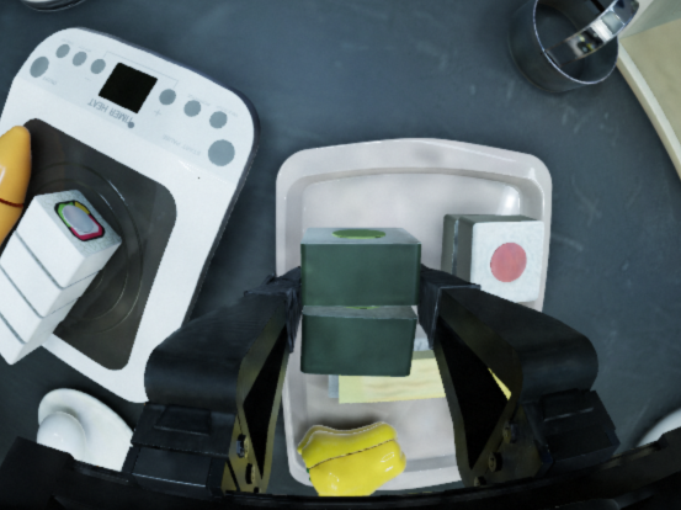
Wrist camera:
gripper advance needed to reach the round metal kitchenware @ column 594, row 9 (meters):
0.08
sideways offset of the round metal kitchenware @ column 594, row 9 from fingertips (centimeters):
13 to the right
